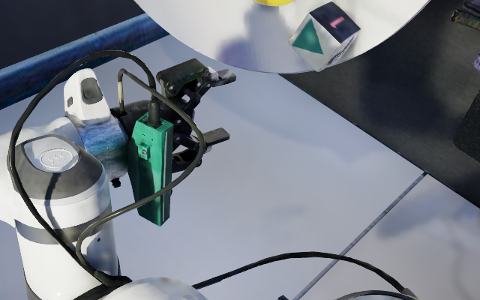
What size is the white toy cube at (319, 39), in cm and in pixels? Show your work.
True size ≈ 10.7 cm
Endpoints: (302, 57), (346, 13)
Size in pixels = √((346 - 302)² + (57 - 13)²) = 62 px
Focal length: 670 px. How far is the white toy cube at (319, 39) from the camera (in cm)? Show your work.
Depth = focal length × true size / size in pixels = 670 × 10.7 / 62 = 115.6 cm
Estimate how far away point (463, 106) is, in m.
1.934
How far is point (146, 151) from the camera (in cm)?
70.6
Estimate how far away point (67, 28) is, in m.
2.140
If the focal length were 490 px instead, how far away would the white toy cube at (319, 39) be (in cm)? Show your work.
Depth = focal length × true size / size in pixels = 490 × 10.7 / 62 = 84.6 cm
